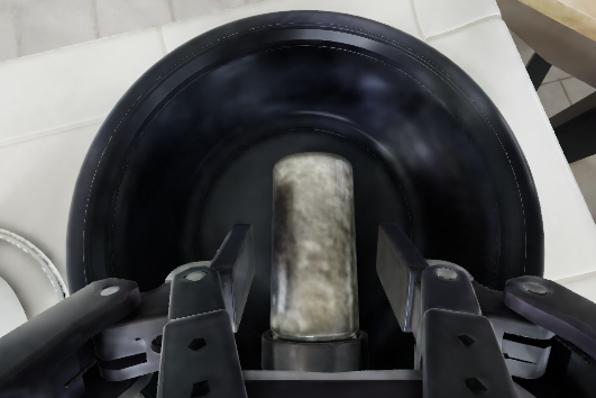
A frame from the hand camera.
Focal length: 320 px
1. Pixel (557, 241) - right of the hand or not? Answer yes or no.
Yes.
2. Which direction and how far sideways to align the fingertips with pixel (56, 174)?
Left: 144 millimeters.
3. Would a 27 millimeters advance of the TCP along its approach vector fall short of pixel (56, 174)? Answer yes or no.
Yes.
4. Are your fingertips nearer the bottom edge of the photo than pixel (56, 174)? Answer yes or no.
Yes.
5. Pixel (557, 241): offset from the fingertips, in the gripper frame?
Right: 129 millimeters, down: 15 millimeters, forward: 36 millimeters.
